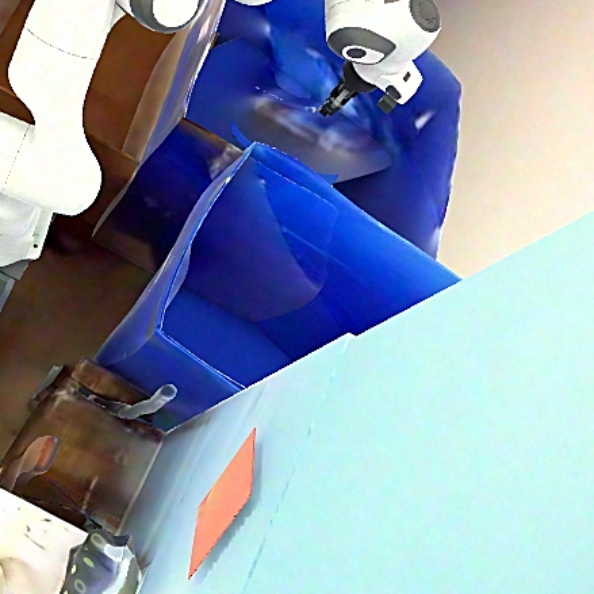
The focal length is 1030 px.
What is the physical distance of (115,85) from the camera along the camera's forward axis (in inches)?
111.89

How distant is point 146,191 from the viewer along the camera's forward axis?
2.370m

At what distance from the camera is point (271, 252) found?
7.605 feet

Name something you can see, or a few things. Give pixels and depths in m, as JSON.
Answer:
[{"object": "brown furnishing", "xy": [98, 452], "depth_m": 2.094}, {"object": "dark patterned bag", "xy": [104, 570], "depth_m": 1.640}]

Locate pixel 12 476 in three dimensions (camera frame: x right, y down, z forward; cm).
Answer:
(-55.3, 35.1, 198.4)

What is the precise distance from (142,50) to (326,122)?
71.9 cm

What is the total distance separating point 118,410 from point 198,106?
75.6 centimetres

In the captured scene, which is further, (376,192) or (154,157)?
(376,192)

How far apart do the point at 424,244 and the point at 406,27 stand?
715mm

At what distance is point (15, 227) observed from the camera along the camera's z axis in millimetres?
1651

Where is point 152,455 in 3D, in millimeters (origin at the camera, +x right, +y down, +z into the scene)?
(-303, 332, 2149)

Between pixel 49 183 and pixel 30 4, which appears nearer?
pixel 49 183

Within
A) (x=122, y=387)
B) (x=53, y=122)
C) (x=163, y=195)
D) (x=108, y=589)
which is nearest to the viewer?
(x=53, y=122)

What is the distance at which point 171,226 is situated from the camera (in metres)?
2.464

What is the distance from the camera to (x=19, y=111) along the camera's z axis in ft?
7.614

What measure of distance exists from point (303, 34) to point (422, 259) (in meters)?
0.652

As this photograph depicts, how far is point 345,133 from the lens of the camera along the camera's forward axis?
98.44 inches

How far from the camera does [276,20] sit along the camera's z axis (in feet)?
7.907
